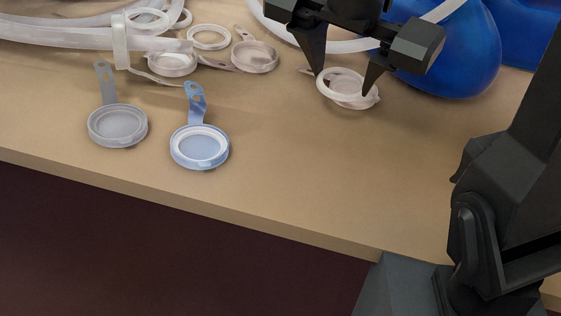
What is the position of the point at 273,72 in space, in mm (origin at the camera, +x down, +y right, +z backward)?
(-109, -9, -683)

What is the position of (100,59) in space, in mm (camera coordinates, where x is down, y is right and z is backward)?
(-121, -222, -658)

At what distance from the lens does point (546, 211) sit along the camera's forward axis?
0.36 metres

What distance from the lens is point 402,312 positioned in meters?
0.45

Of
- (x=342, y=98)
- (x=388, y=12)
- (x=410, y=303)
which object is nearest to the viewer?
(x=410, y=303)

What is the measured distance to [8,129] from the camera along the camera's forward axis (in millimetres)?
549

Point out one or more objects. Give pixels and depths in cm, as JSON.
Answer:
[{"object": "white ring", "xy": [213, 47], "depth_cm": 69.8}, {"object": "white tube", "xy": [72, 36], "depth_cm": 59.5}, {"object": "large cap", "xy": [109, 88], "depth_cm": 57.0}]

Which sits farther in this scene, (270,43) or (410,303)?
(270,43)

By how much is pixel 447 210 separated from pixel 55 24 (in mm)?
524

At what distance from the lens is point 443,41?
533mm

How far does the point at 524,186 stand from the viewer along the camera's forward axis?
33.9 cm

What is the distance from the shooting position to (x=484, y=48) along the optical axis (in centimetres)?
63.7

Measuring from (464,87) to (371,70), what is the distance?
0.17 m

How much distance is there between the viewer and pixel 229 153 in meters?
0.56

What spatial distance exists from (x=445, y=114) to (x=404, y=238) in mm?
221

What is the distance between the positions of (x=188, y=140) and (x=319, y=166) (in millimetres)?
143

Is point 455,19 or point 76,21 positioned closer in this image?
point 455,19

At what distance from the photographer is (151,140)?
0.56 meters
